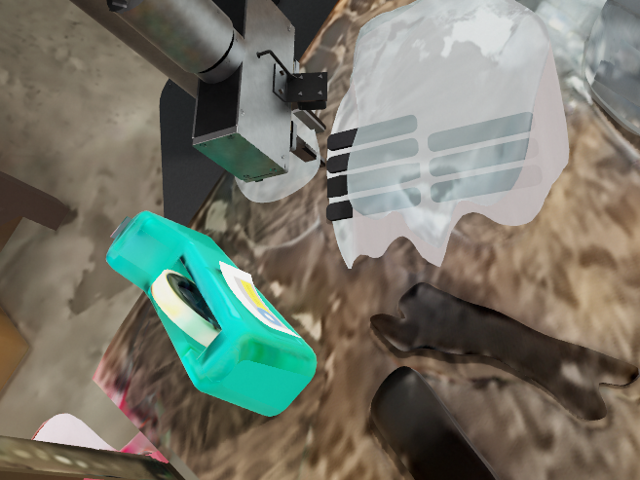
Is the separation between point x=523, y=349 and the camera under 20 cm? Answer yes or no.
no
How far is it from the translucent plastic bag at x=415, y=93 over to the green tape dispenser at x=219, y=300, in centimetres?
approx. 24.4 cm
Give the depth of the green tape dispenser at x=219, y=300 relative to the camera. [centimetres]
approx. 53.4 cm
Estimate the distance that separates point x=252, y=10 and point x=509, y=328. [centimetres]
approx. 31.4 cm
Camera-wise, point x=225, y=162 or point x=110, y=24, which is closer?
point x=225, y=162
From the camera's point of view, is the translucent plastic bag at x=415, y=93 more than 43 cm away? Answer yes or no.
yes
